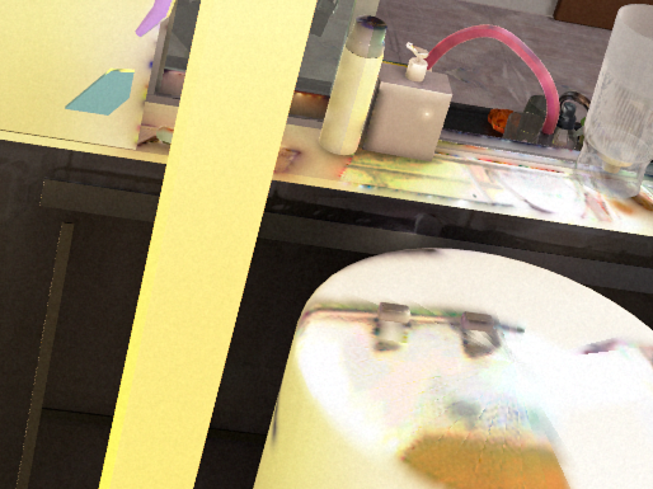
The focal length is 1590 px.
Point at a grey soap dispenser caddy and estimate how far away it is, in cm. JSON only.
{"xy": [404, 130], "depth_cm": 241.1}
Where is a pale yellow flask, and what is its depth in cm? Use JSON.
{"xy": [346, 97], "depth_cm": 234.4}
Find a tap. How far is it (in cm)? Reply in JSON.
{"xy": [524, 48], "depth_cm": 257.3}
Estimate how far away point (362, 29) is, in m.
2.292
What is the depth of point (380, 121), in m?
2.401
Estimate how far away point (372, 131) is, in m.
2.410
